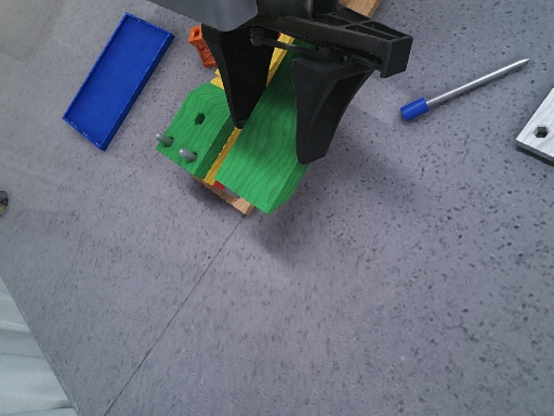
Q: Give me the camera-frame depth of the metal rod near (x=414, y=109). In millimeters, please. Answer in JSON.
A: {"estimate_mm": 396}
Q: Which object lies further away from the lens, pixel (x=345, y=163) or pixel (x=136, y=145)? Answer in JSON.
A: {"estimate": "pixel (x=136, y=145)"}
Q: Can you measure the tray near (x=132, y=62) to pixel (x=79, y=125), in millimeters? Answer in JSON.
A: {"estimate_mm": 105}
